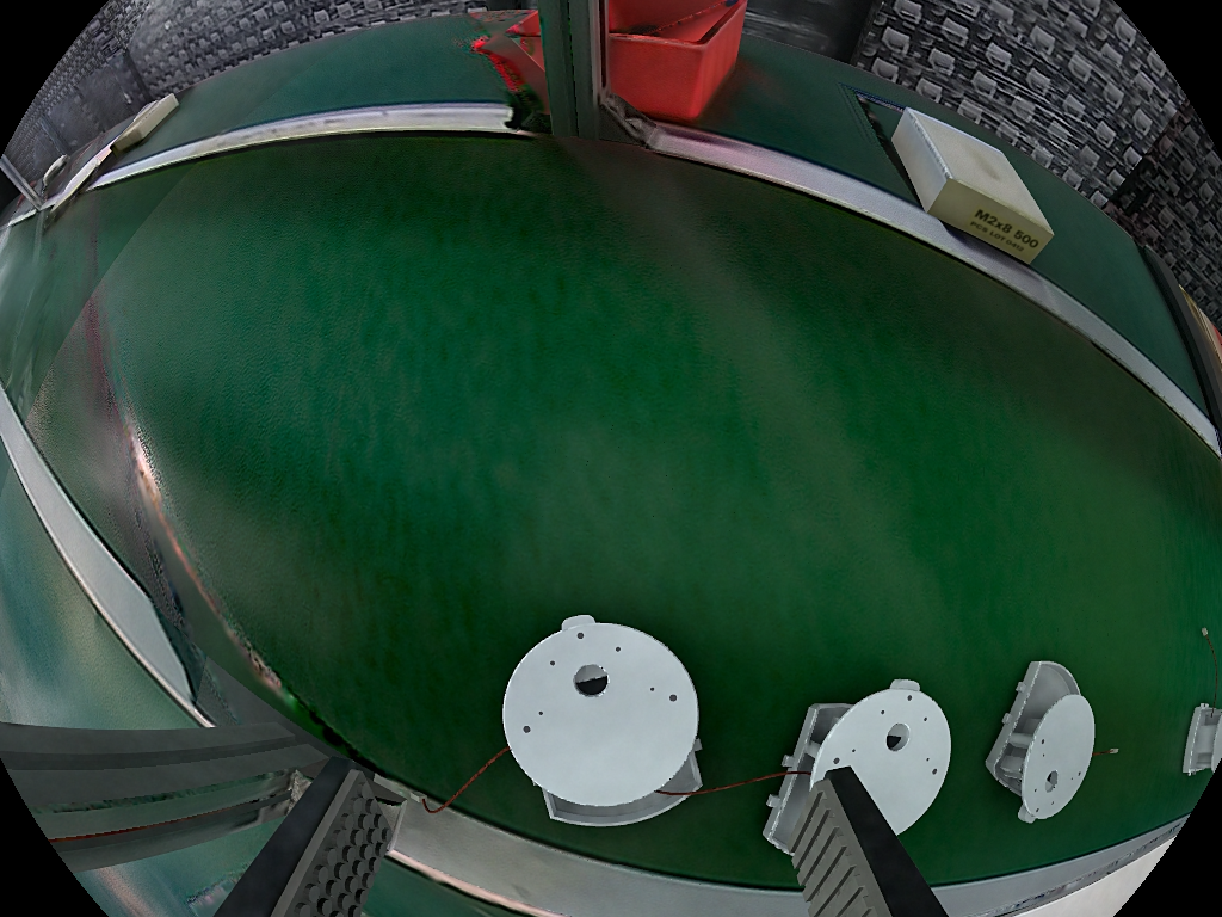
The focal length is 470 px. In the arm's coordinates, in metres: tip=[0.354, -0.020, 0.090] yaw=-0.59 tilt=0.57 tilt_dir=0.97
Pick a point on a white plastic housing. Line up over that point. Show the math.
White plastic housing: pixel (612, 739)
Spot straight below the gripper: (596, 723)
Gap right in the image ≈ 0.006 m
Gap up in the image ≈ -0.005 m
Image right, in the arm's axes = (cos(yaw), sin(yaw)) = (cos(-0.59), sin(-0.59)) = (0.831, -0.556)
Image up, in the arm's axes = (-sin(yaw), cos(yaw)) = (0.556, 0.831)
Move = gap right × image right + gap up × image up = 0.006 × (0.831, -0.556) + (-0.005) × (0.556, 0.831) = (0.002, -0.007) m
New position = tip + move = (0.354, -0.020) + (0.002, -0.007) = (0.356, -0.027) m
Length of the move = √(0.002² + (-0.007)²) = 0.007 m
Lined up to begin with (within 0.02 m)? 0.007 < 0.02, so yes
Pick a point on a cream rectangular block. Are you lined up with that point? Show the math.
Cream rectangular block: pixel (974, 203)
Spot straight below the gripper: (596, 723)
Gap right in the image ≈ 0.290 m
Gap up in the image ≈ 0.309 m
Image right, in the arm's axes = (cos(yaw), sin(yaw)) = (cos(-0.59), sin(-0.59)) = (0.831, -0.556)
Image up, in the arm's axes = (-sin(yaw), cos(yaw)) = (0.556, 0.831)
Move = gap right × image right + gap up × image up = 0.290 × (0.831, -0.556) + 0.309 × (0.556, 0.831) = (0.413, 0.096) m
New position = tip + move = (0.354, -0.020) + (0.413, 0.096) = (0.767, 0.076) m
Length of the move = √(0.413² + 0.096²) = 0.424 m
Lined up (within 0.02 m)? 0.424 ≥ 0.02, so no
